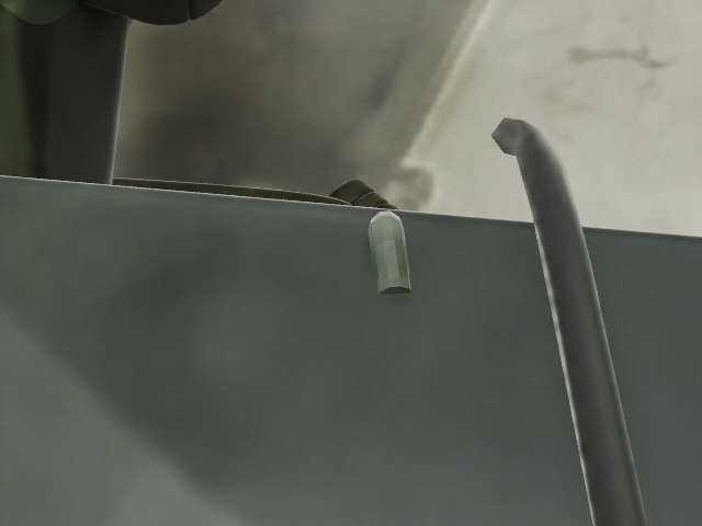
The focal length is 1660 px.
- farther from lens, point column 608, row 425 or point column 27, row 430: Point column 27, row 430
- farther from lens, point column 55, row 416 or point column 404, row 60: Point column 404, row 60
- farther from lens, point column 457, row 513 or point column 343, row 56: Point column 343, row 56
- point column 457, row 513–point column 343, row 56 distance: 41 inches
